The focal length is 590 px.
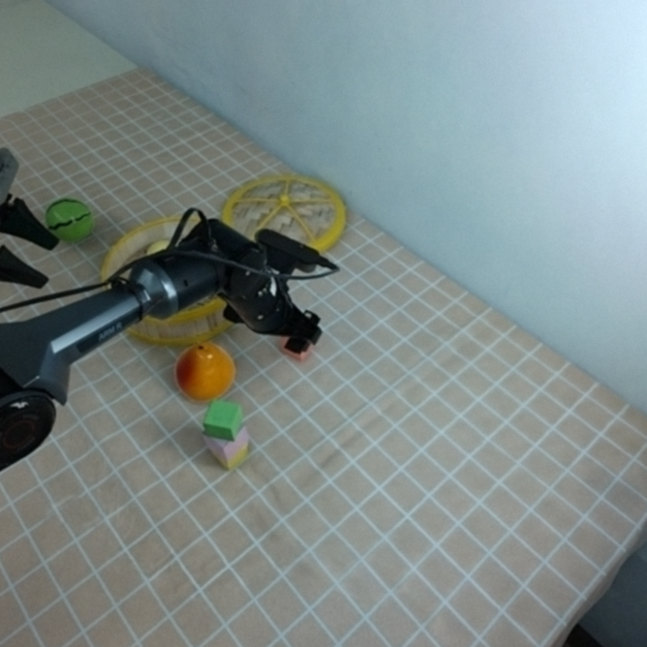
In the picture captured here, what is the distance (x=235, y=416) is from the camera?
67.9 cm

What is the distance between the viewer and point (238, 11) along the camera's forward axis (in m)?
1.029

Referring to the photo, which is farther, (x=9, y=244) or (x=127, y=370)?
(x=9, y=244)

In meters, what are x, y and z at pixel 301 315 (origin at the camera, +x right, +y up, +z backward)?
(-0.026, 0.010, -0.706)

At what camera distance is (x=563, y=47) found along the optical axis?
62.3 cm

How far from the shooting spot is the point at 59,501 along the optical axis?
0.721 m

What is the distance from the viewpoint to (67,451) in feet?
2.510

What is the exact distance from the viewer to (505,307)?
2.962 feet

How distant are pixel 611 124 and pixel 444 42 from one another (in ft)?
0.778

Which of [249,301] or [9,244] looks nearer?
[249,301]

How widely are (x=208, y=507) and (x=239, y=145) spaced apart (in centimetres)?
77.3

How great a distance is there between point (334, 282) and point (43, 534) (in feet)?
1.773

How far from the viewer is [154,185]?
112.7 centimetres

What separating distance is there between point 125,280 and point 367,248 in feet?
1.868

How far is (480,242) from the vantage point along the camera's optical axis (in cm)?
87.0

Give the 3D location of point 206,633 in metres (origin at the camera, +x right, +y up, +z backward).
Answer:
(-0.124, -0.330, -0.625)

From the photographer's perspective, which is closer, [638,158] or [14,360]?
[14,360]
